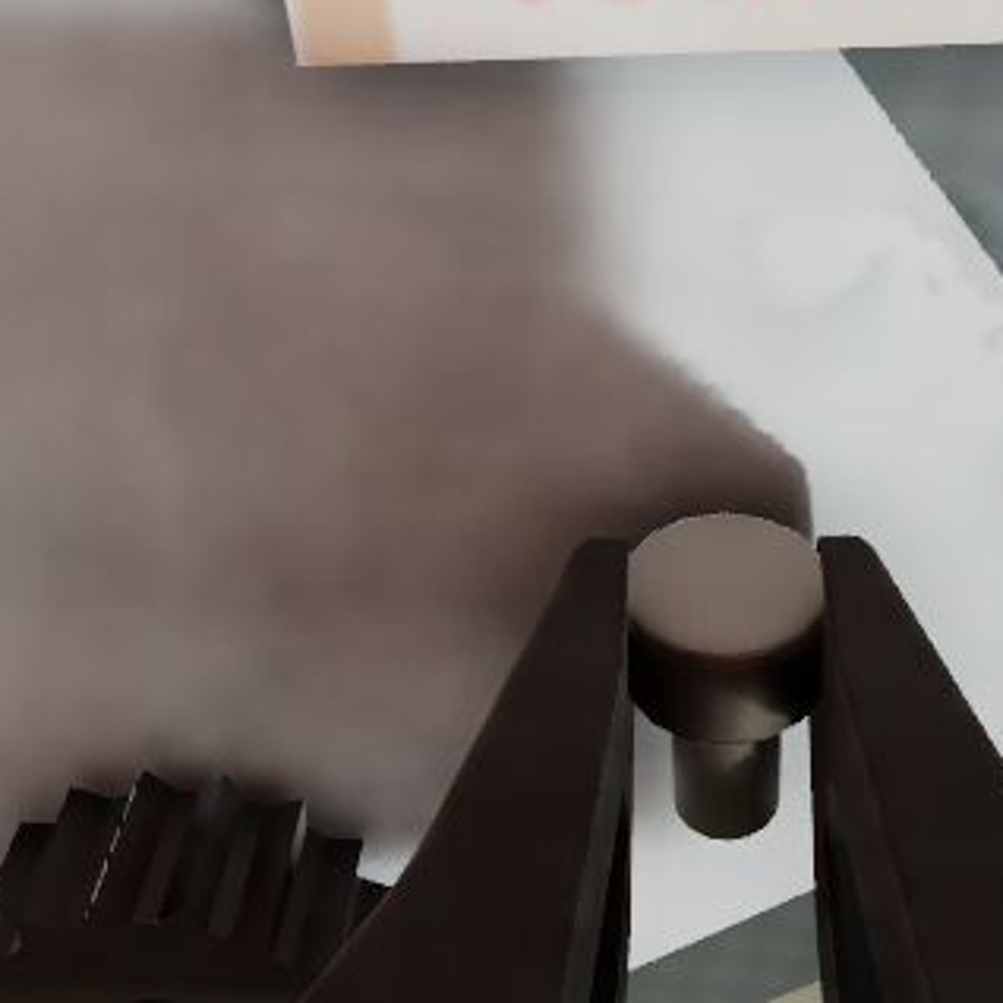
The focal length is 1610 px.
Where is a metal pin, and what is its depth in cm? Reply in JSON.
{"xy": [739, 663], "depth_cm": 9.2}
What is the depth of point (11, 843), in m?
0.12
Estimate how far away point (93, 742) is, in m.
0.12
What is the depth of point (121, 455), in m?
0.11
